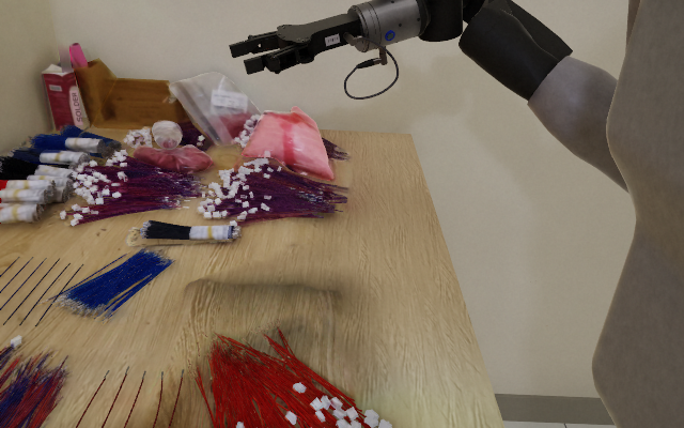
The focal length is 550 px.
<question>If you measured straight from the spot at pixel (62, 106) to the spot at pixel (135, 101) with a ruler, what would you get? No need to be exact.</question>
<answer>13 centimeters.</answer>
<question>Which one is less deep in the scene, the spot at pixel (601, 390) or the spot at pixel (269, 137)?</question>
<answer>The spot at pixel (601, 390).</answer>
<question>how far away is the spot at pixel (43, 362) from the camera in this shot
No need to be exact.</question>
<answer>51 centimeters.</answer>
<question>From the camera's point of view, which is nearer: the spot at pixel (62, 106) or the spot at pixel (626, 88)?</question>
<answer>The spot at pixel (626, 88).</answer>
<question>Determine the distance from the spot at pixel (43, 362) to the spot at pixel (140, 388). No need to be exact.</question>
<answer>10 centimeters.</answer>
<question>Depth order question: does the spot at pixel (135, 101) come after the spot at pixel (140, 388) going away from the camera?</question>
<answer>Yes.</answer>
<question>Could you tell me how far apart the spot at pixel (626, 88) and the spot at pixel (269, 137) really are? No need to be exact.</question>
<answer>68 centimeters.</answer>
